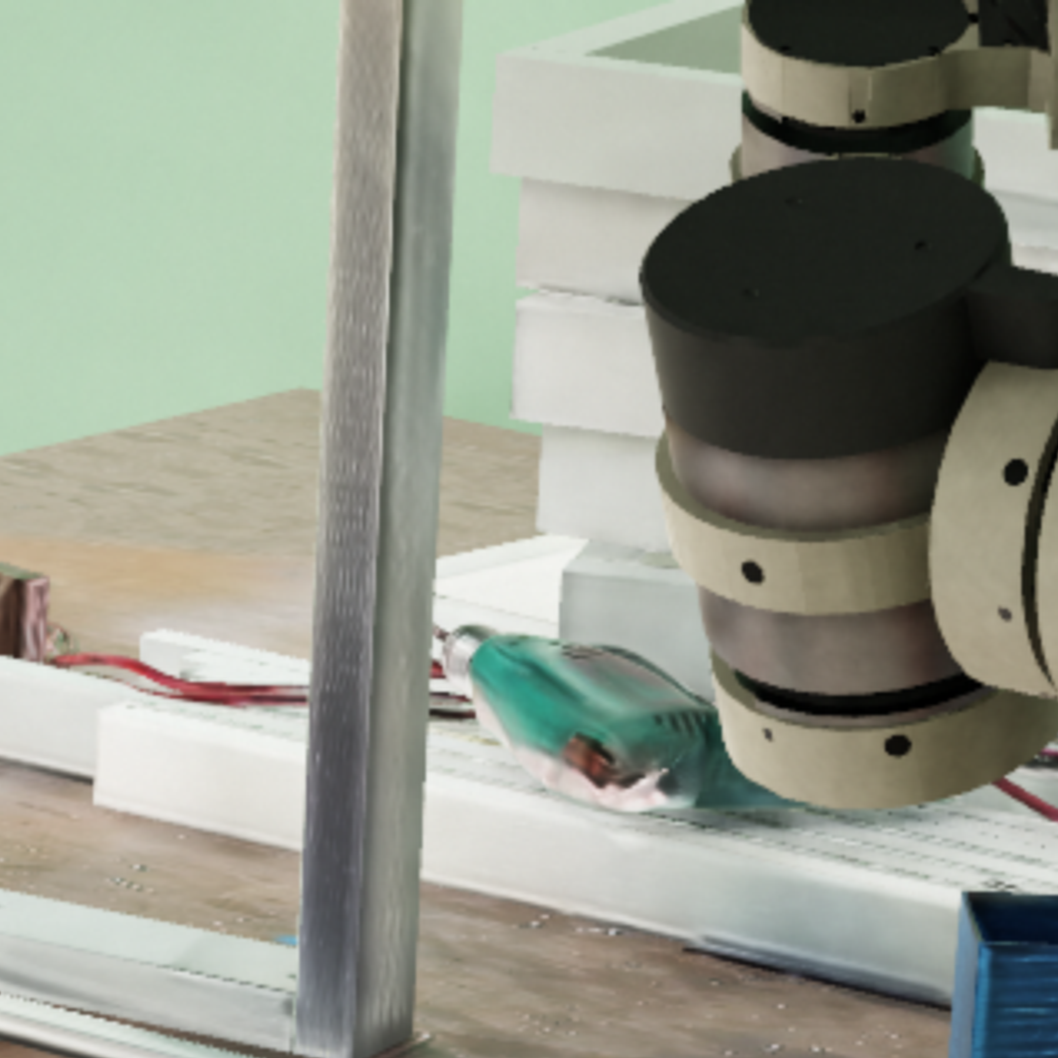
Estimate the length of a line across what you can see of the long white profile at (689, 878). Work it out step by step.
Real size ~ 4.7 cm
Edge pixels: (676, 941), (701, 828)
Size in the image = sqrt((701 - 676)**2 + (941 - 828)**2) = 116 px
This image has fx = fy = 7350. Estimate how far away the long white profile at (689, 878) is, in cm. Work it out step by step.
Distance from the camera = focal length * real size / size in the image = 7350 * 4.7 / 116 = 297.8 cm
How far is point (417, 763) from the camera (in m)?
2.785
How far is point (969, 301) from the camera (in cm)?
209.7
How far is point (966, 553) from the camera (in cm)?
209.4
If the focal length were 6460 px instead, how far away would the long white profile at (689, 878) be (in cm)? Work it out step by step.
Distance from the camera = focal length * real size / size in the image = 6460 * 4.7 / 116 = 261.7 cm
